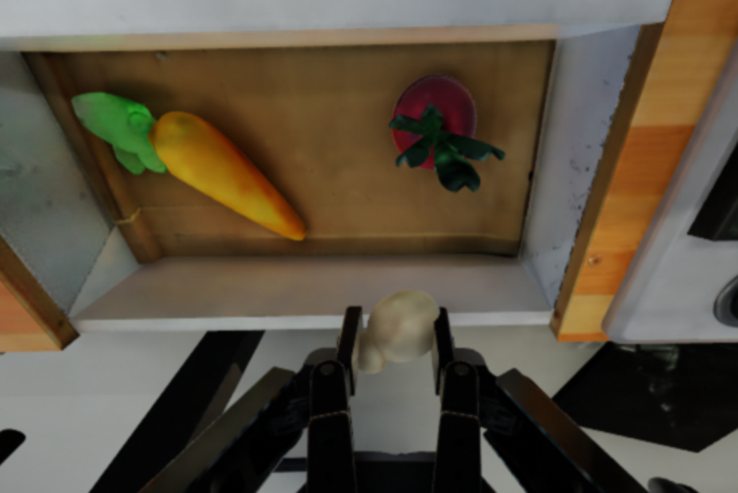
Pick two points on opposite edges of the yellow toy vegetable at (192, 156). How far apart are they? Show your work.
Physical size ≈ 4.1 cm
Endpoints: (183, 181), (207, 122)
Size in pixels = √((207 - 183)² + (181 - 122)²) = 64 px
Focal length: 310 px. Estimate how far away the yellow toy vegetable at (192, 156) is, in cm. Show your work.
Distance = focal length · physical size / size in pixels = 310 · 4.1 / 64 = 19.9 cm
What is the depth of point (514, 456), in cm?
11.0
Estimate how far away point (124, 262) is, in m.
0.25
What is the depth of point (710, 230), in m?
0.14
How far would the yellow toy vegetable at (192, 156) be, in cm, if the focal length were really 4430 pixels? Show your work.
Distance = focal length · physical size / size in pixels = 4430 · 4.1 / 64 = 283.8 cm
